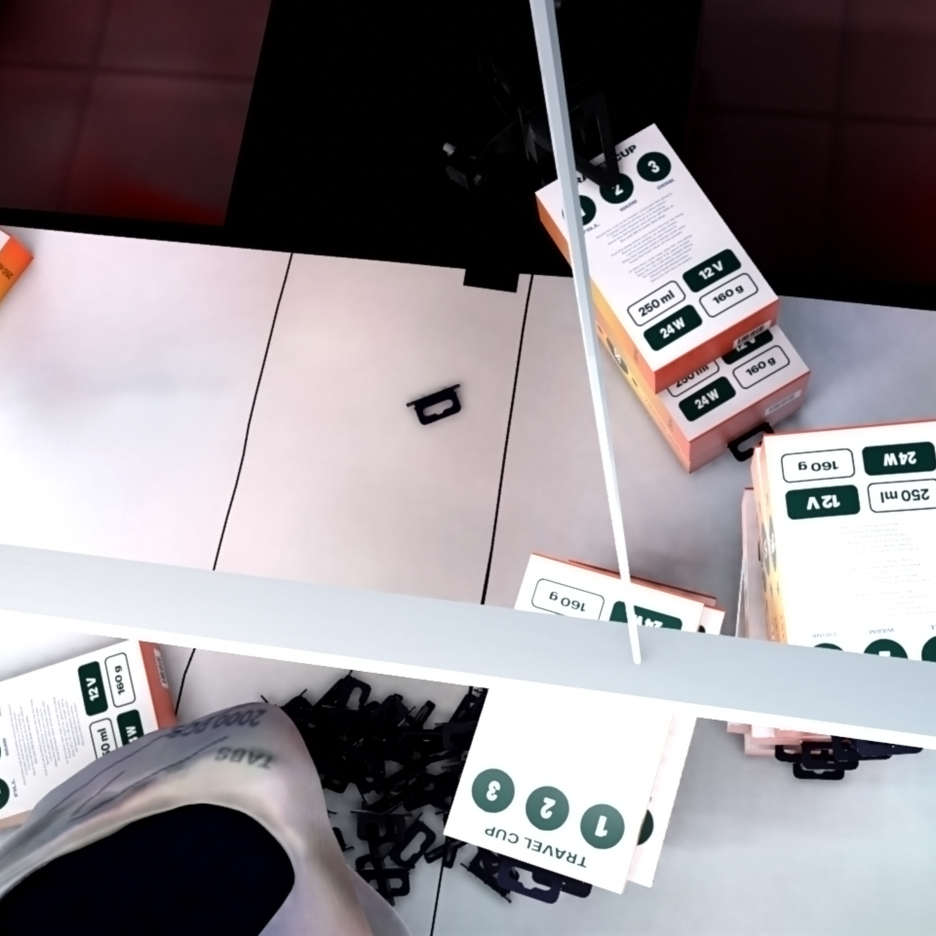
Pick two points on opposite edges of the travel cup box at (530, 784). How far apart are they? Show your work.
Actual span: about 11.7 cm
Edges: (465, 766), (644, 817)
Span in the image = sqrt((644 - 465)^2 + (817 - 766)^2) = 186 px
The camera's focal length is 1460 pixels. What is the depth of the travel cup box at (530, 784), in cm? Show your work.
Distance = focal length * actual span / span in the image = 1460 * 11.7 / 186 = 91.8 cm
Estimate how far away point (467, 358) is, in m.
1.363
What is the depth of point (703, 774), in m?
1.229
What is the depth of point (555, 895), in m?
0.925
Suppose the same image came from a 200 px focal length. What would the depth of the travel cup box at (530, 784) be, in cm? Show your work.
Distance = focal length * actual span / span in the image = 200 * 11.7 / 186 = 12.6 cm
